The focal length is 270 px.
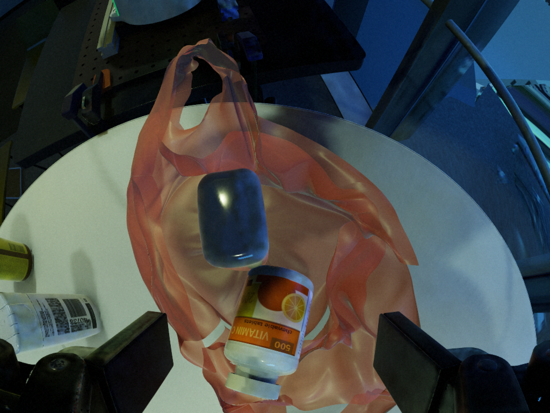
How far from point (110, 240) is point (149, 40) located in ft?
0.996

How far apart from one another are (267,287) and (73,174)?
272mm

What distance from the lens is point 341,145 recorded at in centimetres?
28.0

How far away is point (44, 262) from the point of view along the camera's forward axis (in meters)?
0.233

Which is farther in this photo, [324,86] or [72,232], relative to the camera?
[324,86]

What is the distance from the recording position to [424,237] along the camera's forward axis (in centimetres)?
25.6

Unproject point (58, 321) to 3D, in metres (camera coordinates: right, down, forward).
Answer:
(-0.180, 0.096, 0.157)

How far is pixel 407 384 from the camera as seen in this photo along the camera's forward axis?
51 millimetres

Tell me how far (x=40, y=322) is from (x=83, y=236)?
0.414 feet

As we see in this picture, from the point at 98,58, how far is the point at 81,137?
13.9 cm

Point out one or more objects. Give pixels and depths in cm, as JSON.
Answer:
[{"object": "rounded block", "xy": [222, 230], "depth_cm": 15.2}, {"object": "white bottle", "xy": [66, 316], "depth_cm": 17.0}, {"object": "pill bottle", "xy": [263, 347], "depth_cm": 15.8}]

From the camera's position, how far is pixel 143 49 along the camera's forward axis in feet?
1.051

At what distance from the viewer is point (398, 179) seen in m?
0.272

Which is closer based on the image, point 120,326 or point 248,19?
point 120,326

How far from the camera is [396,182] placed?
0.889ft

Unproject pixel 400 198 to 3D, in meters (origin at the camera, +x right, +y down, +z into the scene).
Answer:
(0.135, -0.008, 0.266)

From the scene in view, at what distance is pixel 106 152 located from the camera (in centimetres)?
27.0

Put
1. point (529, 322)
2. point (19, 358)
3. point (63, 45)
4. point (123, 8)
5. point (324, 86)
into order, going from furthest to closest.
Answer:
1. point (324, 86)
2. point (63, 45)
3. point (123, 8)
4. point (529, 322)
5. point (19, 358)
